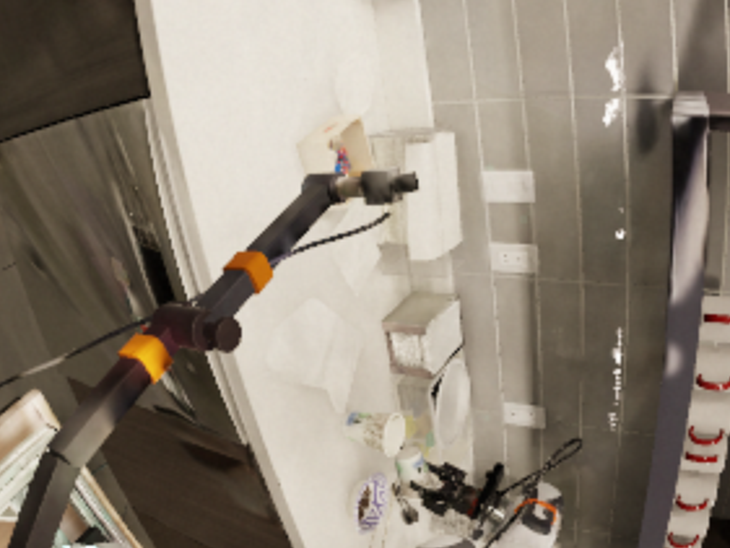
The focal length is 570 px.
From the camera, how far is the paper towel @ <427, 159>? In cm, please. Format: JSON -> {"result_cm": 106.6}
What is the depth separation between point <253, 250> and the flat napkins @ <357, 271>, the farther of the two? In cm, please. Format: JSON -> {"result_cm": 69.5}
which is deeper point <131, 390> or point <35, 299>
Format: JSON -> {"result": "point <35, 299>"}
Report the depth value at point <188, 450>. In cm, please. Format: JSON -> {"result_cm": 116.8}
